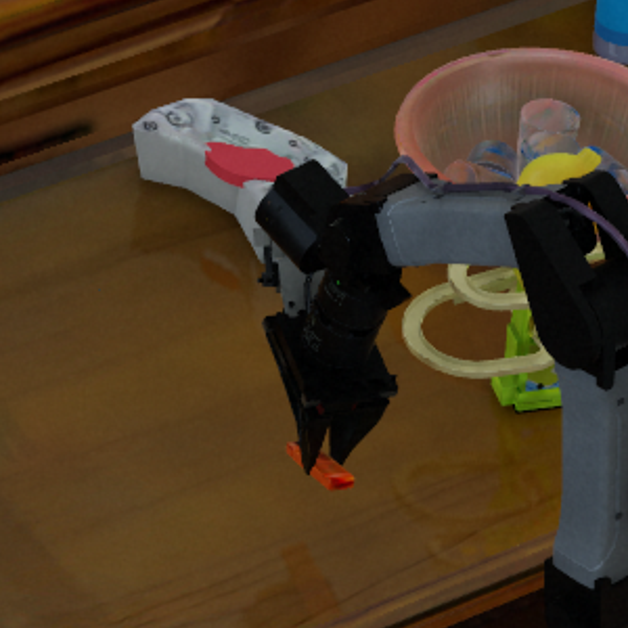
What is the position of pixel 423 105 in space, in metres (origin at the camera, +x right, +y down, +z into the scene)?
(0.096, -0.182, 4.495)

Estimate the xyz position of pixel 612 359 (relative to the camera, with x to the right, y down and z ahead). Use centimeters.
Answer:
(21.9, 3.3, 376.7)

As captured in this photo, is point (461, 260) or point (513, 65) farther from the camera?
point (513, 65)

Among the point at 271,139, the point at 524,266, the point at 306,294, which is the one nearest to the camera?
the point at 524,266

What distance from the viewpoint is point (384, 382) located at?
407.5 centimetres

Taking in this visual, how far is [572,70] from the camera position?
4.552 meters

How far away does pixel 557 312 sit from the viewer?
3.761 meters

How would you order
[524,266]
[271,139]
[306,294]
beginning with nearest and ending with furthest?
[524,266], [306,294], [271,139]

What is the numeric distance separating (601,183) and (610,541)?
27.8 cm

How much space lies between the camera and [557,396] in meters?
4.306

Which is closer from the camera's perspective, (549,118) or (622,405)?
(622,405)

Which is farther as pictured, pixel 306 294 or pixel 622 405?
pixel 306 294

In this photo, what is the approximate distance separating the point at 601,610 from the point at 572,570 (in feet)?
0.123

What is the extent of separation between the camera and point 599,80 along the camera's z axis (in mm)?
4546

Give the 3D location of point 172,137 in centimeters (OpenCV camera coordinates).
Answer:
(-12.3, -15.4, 448.6)

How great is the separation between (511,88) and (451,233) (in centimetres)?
71.1

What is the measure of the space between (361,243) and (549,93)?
666 millimetres

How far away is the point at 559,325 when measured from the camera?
3.765 m

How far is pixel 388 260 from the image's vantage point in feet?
12.893

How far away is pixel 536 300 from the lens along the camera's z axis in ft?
12.385

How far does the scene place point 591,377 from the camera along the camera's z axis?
378.0cm

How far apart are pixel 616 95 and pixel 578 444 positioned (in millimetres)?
766

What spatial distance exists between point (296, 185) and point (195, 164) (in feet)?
1.599
